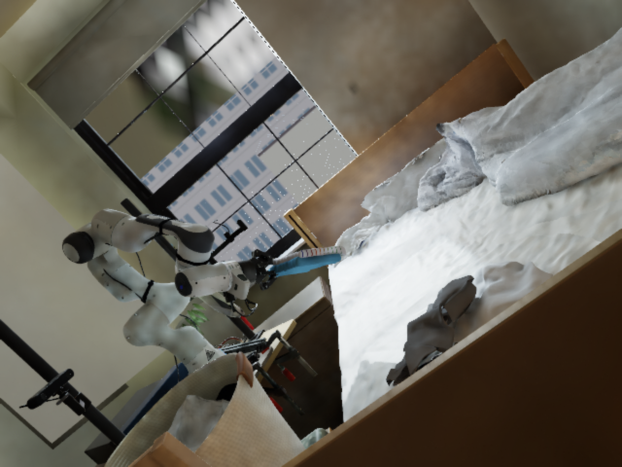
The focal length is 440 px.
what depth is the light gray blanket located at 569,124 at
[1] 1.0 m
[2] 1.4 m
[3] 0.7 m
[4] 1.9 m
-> 2
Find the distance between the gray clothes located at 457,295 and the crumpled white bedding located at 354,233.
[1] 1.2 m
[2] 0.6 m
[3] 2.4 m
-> 1
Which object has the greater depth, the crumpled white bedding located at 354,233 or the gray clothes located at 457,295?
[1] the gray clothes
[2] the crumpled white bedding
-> 2
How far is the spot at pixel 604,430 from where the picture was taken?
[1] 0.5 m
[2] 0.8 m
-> 1
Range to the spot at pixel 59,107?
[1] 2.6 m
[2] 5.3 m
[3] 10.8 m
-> 1
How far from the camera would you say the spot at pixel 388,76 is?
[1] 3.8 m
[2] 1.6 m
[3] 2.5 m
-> 3
